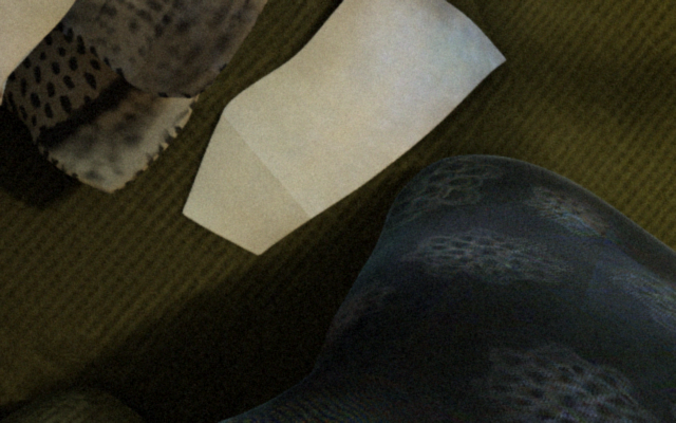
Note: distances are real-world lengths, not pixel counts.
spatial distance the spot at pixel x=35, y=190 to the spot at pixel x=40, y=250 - 31 mm.
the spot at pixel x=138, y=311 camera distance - 846 mm.
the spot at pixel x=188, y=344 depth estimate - 849 mm.
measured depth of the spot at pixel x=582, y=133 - 924 mm.
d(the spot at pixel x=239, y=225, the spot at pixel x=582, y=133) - 208 mm.
